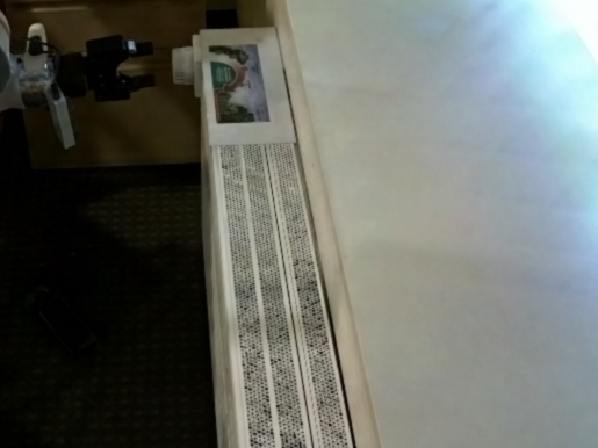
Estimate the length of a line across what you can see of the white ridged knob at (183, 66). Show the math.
Real span ≈ 5.9 cm
Edges: (182, 47), (184, 84)
Span in the image = √((184 − 182)² + (84 − 47)²) = 37 px
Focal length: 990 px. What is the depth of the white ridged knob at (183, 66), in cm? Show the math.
Depth = focal length × real span / span in the image = 990 × 5.9 / 37 = 157.9 cm
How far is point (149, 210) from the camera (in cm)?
218.0
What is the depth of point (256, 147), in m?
1.372
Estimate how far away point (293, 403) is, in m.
1.039
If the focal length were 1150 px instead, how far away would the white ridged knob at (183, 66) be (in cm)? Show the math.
Depth = focal length × real span / span in the image = 1150 × 5.9 / 37 = 183.4 cm
